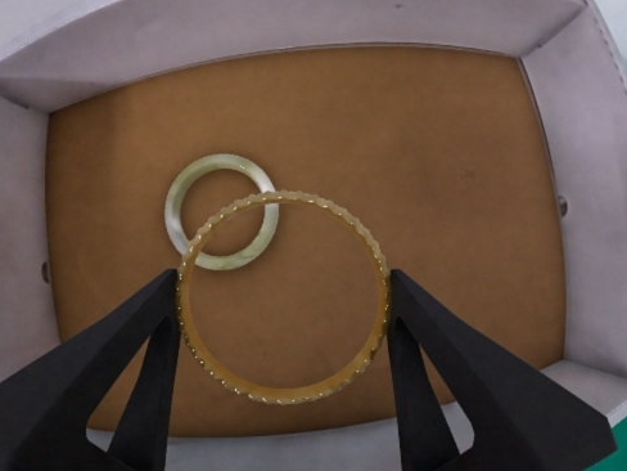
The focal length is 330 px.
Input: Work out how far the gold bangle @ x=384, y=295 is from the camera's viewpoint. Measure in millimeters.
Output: I'd estimate 96 millimeters.
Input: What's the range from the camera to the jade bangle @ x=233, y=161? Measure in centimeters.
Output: Somewhere near 21 centimeters.
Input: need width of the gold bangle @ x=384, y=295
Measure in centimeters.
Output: It measures about 7 centimeters.
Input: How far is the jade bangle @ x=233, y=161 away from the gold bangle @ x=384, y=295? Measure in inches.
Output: It's about 6 inches.
